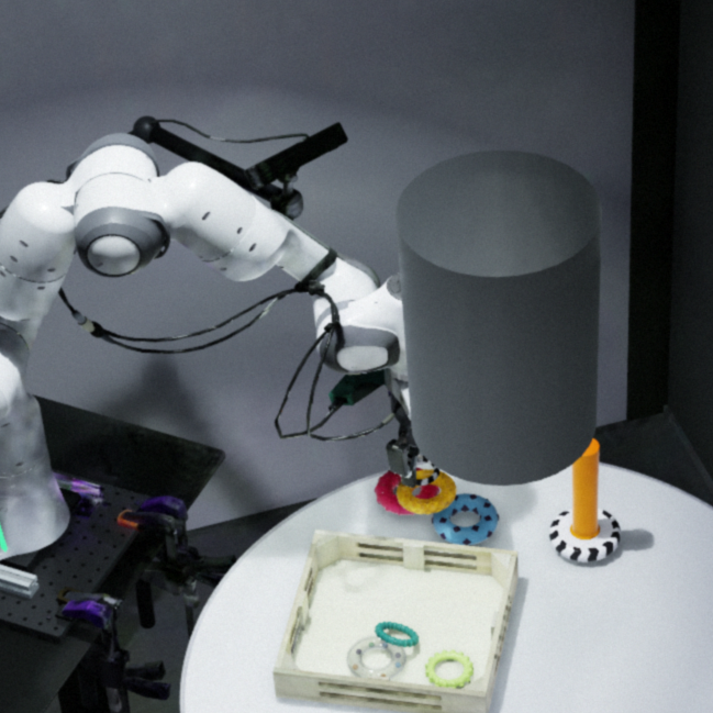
[request] What's the z-distance of the yellow ring at pixel (441, 499) from the camera? Answer in a sentence.
[reply] The yellow ring at pixel (441, 499) has a depth from the camera of 12.8 feet.
[request] The lime green ring at pixel (429, 668) and the yellow ring at pixel (441, 499): distance? Answer in a sentence.
[reply] Measured in 3D, the distance from the lime green ring at pixel (429, 668) to the yellow ring at pixel (441, 499) is 1.0 feet.
[request] how far between the orange post at pixel (571, 539) and the blue ring at pixel (450, 534)
Answer in a sentence.
[reply] A straight line from the orange post at pixel (571, 539) to the blue ring at pixel (450, 534) would be 0.6 feet long.
[request] How far from the spot at pixel (672, 587) is the wooden tray at pixel (324, 626)? Answer in a sentence.
[reply] The direct distance between the wooden tray at pixel (324, 626) and the spot at pixel (672, 587) works out to 1.7 feet.
[request] the camera and the spot at pixel (35, 581) more than 30 feet apart?
[reply] no
[request] How far from the camera would you say the blue ring at pixel (450, 534) is? Answer in a sentence.
[reply] From the lens, the blue ring at pixel (450, 534) is about 12.8 feet away.
